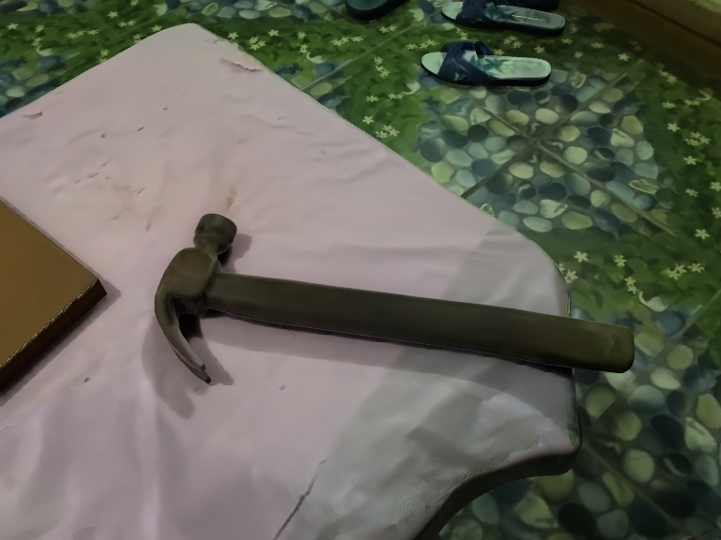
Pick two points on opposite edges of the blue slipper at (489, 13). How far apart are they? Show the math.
Real size ≈ 26.7 cm
Endpoints: (441, 8), (565, 22)
Size in the image = √((565 - 441)² + (22 - 8)²) = 125 px
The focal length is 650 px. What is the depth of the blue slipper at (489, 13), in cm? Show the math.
Distance from the camera = focal length · real size / size in the image = 650 · 26.7 / 125 = 138.8 cm
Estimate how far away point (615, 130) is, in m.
1.224
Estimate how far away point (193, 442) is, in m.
0.398
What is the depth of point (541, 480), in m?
0.847
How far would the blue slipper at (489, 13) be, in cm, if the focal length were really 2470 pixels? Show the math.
Distance from the camera = focal length · real size / size in the image = 2470 · 26.7 / 125 = 527.6 cm
